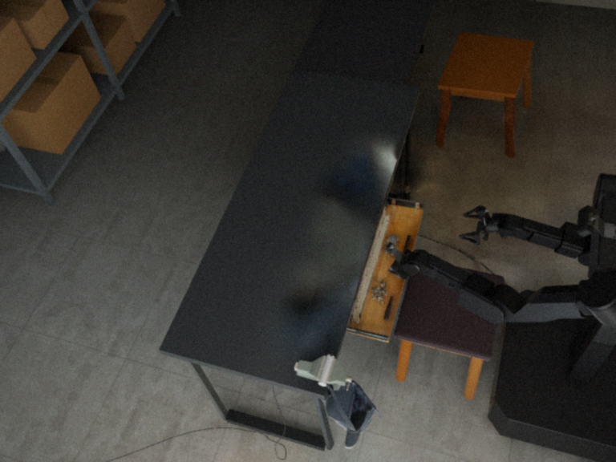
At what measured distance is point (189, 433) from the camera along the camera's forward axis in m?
2.797

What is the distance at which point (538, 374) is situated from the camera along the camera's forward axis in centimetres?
254.6

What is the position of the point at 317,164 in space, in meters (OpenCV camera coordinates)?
(0.038, -0.277, 2.566)

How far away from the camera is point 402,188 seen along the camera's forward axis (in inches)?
131.26

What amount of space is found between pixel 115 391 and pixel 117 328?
13.09 inches

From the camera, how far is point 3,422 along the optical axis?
2911mm

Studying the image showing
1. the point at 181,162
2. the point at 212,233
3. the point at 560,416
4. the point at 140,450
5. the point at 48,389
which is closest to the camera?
the point at 560,416

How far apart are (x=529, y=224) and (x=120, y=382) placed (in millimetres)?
1988

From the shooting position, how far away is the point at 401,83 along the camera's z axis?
2796 millimetres

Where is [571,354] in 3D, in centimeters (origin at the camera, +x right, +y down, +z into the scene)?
(108.1, 50.9, 255.0)

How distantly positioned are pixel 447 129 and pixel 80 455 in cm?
261.6

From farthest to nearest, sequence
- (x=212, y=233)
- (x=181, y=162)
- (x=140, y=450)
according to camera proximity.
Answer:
(x=181, y=162) → (x=212, y=233) → (x=140, y=450)

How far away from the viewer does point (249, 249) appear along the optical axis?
92.67 inches

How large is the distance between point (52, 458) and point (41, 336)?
2.102 ft

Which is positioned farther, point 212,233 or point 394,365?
point 212,233

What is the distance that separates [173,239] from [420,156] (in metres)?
1.481

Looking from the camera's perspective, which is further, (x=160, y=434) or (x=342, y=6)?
(x=342, y=6)

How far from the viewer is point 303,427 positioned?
2763mm

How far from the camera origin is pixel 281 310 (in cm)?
219.4

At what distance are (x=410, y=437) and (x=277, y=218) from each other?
113.3cm

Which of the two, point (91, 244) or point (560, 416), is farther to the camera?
point (91, 244)

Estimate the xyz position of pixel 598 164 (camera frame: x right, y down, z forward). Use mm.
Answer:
(1612, -371, 3445)

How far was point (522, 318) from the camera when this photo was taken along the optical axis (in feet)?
6.482
